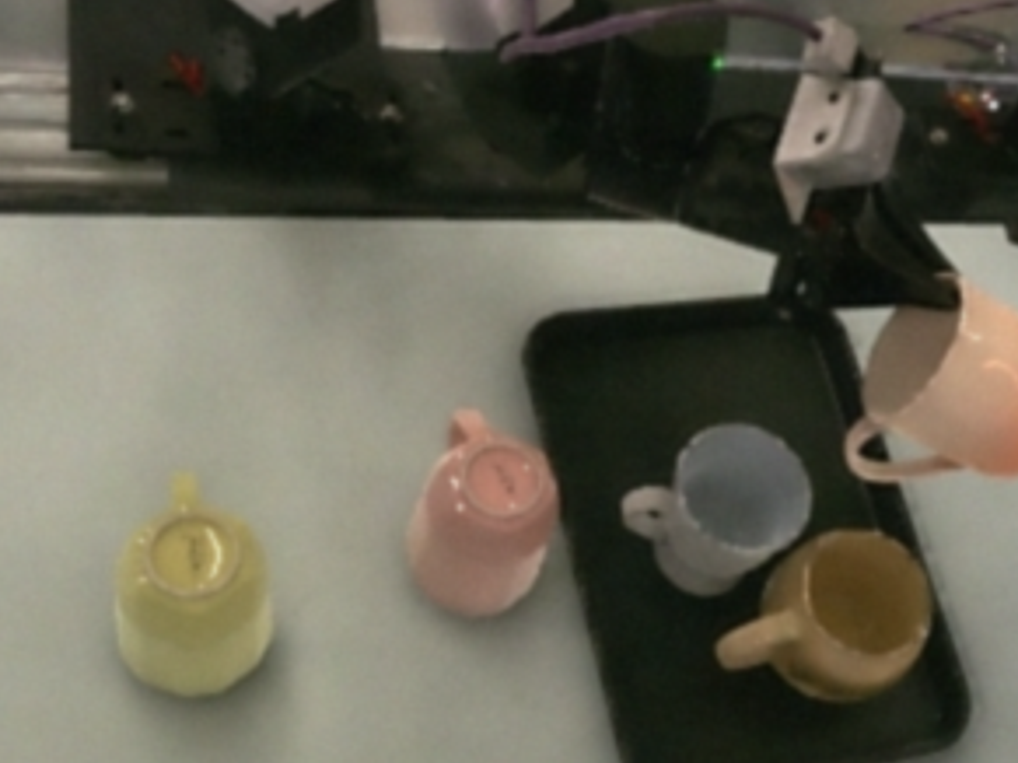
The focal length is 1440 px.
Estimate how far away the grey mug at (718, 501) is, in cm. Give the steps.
Physical size ~ 8.2 cm
Opposite edges: (682, 453), (763, 559)
Size in pixels = sqrt((763 - 682)**2 + (559 - 453)**2) = 133 px
Distance = focal length * physical size / size in pixels = 1440 * 8.2 / 133 = 88.8 cm
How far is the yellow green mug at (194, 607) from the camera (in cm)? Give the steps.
Physical size ~ 12.5 cm
Opposite edges: (194, 473), (194, 696)
Size in pixels = 696 - 473 = 223 px
Distance = focal length * physical size / size in pixels = 1440 * 12.5 / 223 = 80.7 cm
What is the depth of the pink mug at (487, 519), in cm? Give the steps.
Physical size ~ 7.6 cm
Opposite edges: (424, 494), (548, 543)
Size in pixels = sqrt((548 - 424)**2 + (543 - 494)**2) = 133 px
Distance = focal length * physical size / size in pixels = 1440 * 7.6 / 133 = 82.3 cm
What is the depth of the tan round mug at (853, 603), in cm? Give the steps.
Physical size ~ 11.0 cm
Opposite edges: (791, 683), (899, 546)
Size in pixels = sqrt((899 - 791)**2 + (683 - 546)**2) = 174 px
Distance = focal length * physical size / size in pixels = 1440 * 11.0 / 174 = 91.0 cm
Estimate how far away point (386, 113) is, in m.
1.01
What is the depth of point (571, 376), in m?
0.98
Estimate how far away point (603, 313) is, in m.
0.98
